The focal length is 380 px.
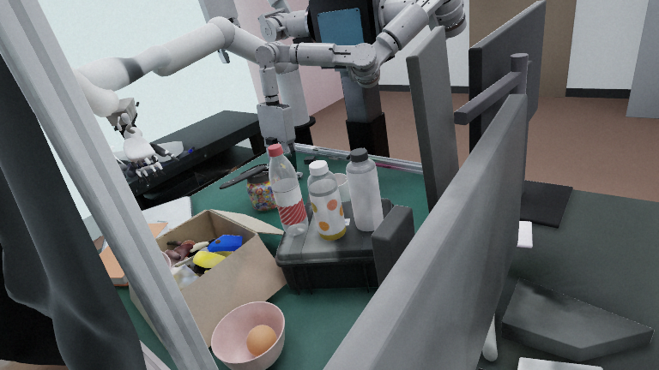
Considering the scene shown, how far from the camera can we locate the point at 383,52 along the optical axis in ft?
4.161

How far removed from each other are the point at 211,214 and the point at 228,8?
1.047 meters

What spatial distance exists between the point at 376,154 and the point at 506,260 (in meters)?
1.152

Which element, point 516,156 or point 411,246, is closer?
point 411,246

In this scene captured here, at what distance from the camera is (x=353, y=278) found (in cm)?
86.5

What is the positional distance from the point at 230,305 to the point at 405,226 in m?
0.503

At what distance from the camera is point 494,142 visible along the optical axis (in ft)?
1.620

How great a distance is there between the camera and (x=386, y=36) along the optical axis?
4.083 feet

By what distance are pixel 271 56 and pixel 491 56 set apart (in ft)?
2.415

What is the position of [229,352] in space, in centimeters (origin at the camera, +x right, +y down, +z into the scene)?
(-20.3, 34.0, 77.3)

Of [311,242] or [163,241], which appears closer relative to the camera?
[311,242]

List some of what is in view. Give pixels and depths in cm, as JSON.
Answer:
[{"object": "white bottle", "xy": [367, 173], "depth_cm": 79.1}, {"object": "grey angular block", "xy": [529, 301], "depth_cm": 72.6}, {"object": "clear plastic bottle", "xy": [281, 178], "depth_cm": 82.6}, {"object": "monitor", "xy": [427, 311], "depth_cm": 32.9}]

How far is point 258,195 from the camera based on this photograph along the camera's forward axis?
1.238 m

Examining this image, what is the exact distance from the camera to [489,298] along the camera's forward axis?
0.569 metres

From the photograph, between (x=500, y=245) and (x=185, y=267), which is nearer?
(x=500, y=245)

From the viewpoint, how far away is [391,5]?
140.2 cm

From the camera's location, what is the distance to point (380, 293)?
0.985ft

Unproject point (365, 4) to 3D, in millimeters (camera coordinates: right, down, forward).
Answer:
(133, -675, 1425)
